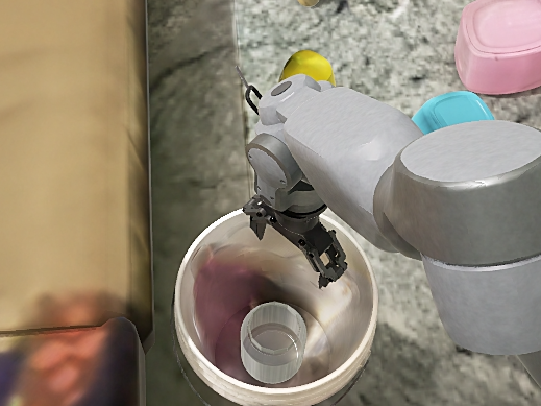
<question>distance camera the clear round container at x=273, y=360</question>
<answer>1.21 m</answer>
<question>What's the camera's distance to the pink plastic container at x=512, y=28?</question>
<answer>1.47 m</answer>
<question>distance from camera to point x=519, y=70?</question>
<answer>1.47 m</answer>
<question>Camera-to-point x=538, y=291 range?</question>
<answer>0.47 m</answer>
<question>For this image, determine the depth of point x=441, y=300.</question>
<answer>0.50 m</answer>
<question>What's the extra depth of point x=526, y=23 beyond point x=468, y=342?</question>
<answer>0.97 m</answer>
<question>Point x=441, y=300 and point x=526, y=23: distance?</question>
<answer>1.08 m</answer>
